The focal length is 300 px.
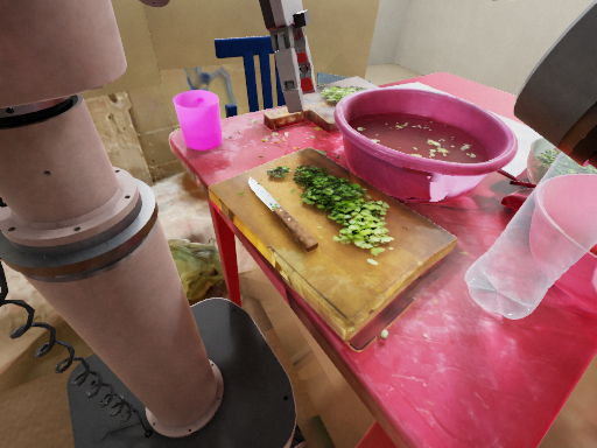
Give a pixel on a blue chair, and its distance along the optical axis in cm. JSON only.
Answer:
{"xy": [239, 48], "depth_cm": 124.5}

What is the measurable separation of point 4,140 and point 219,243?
703 millimetres

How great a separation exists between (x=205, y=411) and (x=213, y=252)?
61.4cm

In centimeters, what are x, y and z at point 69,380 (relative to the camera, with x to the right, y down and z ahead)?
(-60.4, 41.4, 78.2)

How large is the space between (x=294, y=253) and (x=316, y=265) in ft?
0.12

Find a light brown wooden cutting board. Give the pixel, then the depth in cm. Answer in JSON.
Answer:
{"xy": [330, 279], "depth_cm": 39.6}

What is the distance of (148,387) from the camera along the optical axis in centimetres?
52.7

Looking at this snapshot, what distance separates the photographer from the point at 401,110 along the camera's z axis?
2.449 feet

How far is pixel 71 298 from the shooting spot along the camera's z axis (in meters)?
0.33

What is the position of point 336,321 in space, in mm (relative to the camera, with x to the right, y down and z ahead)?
(45, 117, 356)

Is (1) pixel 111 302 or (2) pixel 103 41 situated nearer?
(2) pixel 103 41

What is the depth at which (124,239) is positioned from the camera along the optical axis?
32.4 cm

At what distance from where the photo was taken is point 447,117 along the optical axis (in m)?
0.71

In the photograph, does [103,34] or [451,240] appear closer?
[103,34]

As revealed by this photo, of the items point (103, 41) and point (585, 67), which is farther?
point (103, 41)

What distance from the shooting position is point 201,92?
0.67m

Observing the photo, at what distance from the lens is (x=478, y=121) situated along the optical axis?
0.66 m

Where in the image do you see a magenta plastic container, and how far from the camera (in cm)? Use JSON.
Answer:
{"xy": [204, 121], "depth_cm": 62.9}

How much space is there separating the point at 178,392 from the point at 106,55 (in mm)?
598

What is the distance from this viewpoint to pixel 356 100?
68.9 cm
